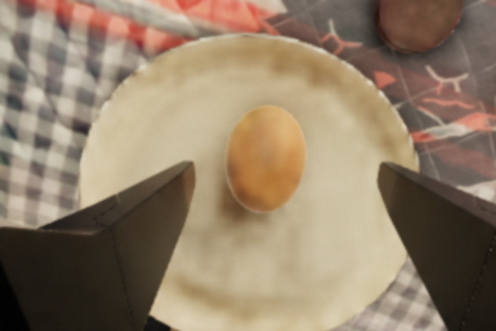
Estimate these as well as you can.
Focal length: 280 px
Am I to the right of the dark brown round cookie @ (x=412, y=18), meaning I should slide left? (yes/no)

no

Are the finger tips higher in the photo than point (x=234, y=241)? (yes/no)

Yes.

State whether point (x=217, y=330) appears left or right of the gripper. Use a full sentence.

To line up with point (x=217, y=330), the gripper must shift left.

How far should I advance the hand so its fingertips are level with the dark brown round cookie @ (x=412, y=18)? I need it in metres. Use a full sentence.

To be level with the dark brown round cookie @ (x=412, y=18), the gripper must still advance 0.062 metres.

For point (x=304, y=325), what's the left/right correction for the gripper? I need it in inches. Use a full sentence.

The horizontal offset in the image from the tool tip to point (x=304, y=325) is 0.7 inches right.

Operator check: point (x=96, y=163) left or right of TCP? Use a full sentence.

To line up with point (x=96, y=163), the gripper must shift left.

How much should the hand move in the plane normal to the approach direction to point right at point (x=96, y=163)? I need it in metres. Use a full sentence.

Aligning the claw with point (x=96, y=163) in gripper coordinates takes 0.107 metres left and 0.019 metres down.

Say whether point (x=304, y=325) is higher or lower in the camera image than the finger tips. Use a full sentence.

In the camera image, point (x=304, y=325) appears lower than the finger tips.

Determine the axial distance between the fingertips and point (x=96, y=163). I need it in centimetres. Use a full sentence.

Measured along the approach axis, the fingertips are short of point (x=96, y=163) by 4.4 centimetres.

